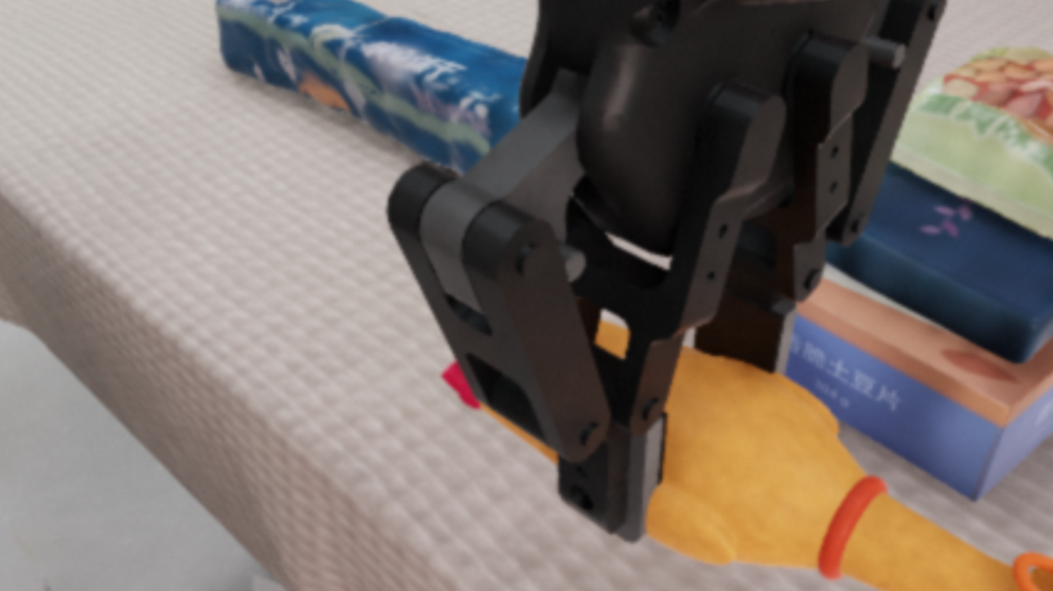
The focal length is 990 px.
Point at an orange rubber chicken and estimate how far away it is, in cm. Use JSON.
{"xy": [777, 503], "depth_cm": 20.3}
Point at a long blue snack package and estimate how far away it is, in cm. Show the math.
Pixel: (320, 53)
Endpoints: (348, 113), (383, 15)
Apparent size = sqrt((383 - 348)^2 + (113 - 15)^2) = 104 px
Actual size ≈ 4.8 cm
Depth = focal length * actual size / apparent size = 990 * 4.8 / 104 = 45.7 cm
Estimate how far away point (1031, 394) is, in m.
0.26
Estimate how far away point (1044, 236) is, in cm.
27.6
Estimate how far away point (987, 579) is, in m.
0.19
